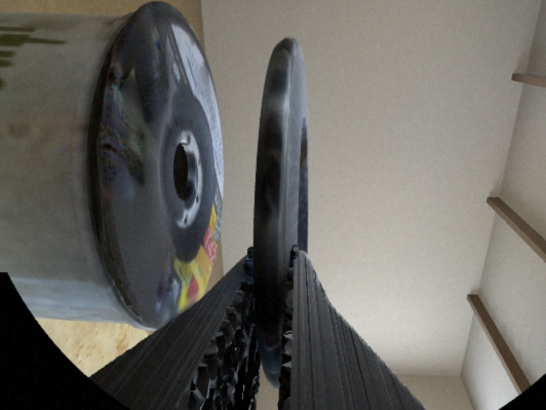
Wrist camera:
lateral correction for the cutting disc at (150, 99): left
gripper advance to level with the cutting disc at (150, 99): 0.025 meters
